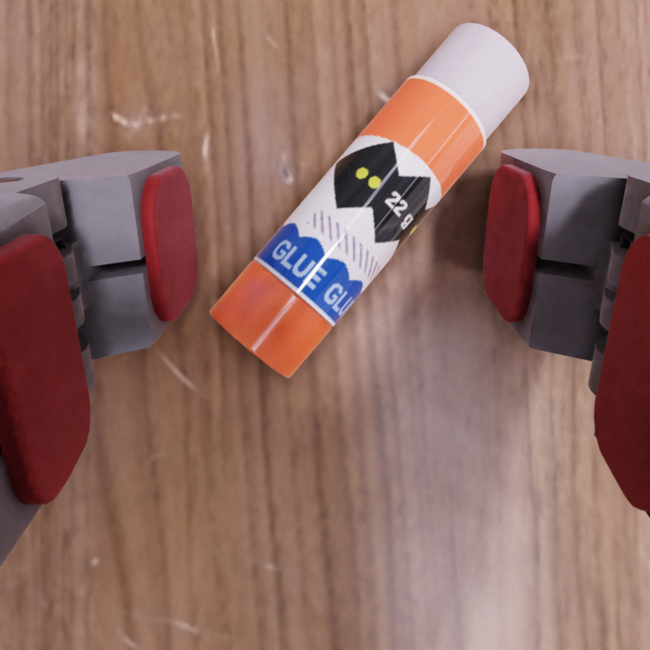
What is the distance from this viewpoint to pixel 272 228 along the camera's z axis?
0.163m

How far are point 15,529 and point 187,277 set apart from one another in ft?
0.251

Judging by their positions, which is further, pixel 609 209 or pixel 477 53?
pixel 477 53

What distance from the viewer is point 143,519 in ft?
0.519

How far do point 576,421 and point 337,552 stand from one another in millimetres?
75

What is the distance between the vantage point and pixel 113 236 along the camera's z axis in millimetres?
106

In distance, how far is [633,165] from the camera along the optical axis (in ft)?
0.366

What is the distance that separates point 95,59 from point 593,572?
20.0 cm

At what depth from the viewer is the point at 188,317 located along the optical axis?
0.530 feet

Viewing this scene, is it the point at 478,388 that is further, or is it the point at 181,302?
the point at 478,388

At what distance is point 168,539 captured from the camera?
0.158 meters

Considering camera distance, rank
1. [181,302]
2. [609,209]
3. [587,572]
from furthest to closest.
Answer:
[587,572] > [181,302] > [609,209]

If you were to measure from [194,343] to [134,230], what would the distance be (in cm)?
5.8

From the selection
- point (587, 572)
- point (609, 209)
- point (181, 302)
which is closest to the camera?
point (609, 209)

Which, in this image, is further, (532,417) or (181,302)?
(532,417)

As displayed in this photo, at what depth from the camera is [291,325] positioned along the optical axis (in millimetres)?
135

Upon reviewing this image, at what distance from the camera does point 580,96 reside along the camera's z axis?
16.4 cm

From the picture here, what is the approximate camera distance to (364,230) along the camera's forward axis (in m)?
0.135

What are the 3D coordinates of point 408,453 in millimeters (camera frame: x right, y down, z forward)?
(23, 35, 158)

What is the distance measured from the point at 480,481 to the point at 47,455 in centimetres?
12.0

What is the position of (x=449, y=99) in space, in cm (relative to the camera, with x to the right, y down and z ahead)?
(2.9, -5.3, 13.6)

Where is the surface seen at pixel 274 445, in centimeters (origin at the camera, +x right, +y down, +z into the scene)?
(-1.4, 3.3, 15.9)

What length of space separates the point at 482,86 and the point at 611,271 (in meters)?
0.065
